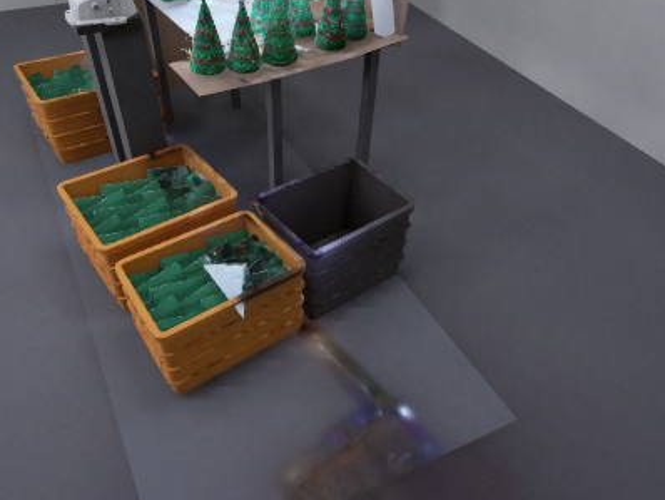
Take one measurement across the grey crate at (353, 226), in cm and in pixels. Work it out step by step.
True size: about 46.4 cm
Edge pixels: (315, 170), (374, 285)
Size in the image = sqrt((374 - 315)^2 + (285 - 170)^2) = 129 px
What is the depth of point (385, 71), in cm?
331.0
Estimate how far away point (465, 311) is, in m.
2.012
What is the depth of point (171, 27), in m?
2.853
